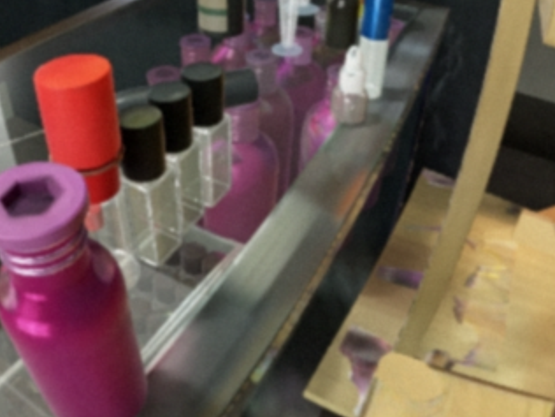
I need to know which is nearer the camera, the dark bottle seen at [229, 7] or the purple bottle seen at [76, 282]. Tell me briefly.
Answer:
The purple bottle, I think.
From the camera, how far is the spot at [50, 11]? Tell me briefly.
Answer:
Around 1.520 meters.
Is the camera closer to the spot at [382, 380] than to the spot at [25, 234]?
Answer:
no
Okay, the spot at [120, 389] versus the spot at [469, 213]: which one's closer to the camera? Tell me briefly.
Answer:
The spot at [120, 389] sits closer.
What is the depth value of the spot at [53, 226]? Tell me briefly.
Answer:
It's roughly 0.125 meters from the lens.
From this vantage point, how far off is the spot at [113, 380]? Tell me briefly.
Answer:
Around 0.172 meters.
